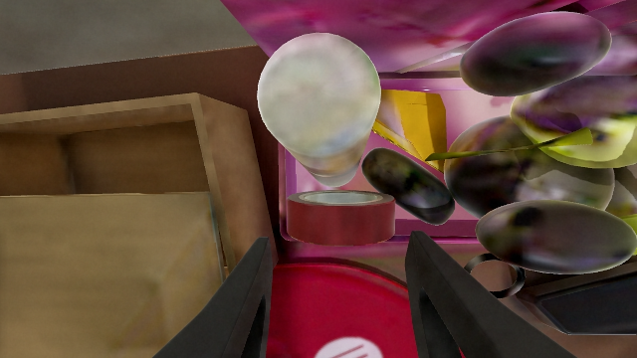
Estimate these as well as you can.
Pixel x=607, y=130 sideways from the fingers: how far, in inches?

2.5 inches to the right

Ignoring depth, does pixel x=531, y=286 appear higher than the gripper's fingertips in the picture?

no

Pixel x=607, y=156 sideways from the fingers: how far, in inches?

2.6 inches to the right

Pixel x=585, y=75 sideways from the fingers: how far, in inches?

2.4 inches to the right

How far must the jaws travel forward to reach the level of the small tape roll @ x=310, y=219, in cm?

roughly 1.1 centimeters

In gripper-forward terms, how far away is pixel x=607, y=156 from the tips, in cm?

roughly 0.6 centimeters

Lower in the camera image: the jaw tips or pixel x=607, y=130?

the jaw tips

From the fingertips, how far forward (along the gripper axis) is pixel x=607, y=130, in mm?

roughly 6 millimeters

